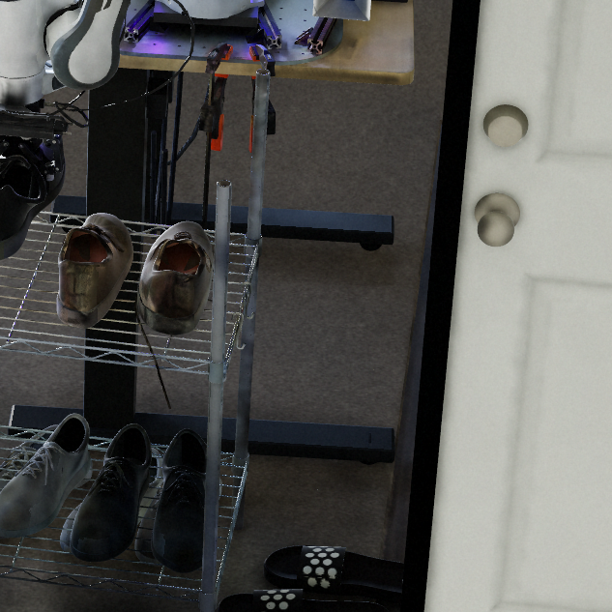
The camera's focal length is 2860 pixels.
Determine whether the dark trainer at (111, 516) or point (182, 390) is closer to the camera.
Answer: dark trainer at (111, 516)
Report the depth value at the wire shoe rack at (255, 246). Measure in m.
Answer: 4.65
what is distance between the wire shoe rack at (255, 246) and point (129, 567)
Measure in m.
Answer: 0.61
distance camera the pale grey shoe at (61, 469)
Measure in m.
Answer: 4.69
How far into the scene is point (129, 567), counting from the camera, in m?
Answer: 4.84
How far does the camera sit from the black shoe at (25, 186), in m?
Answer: 4.47
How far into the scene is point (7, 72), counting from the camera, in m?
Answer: 4.28
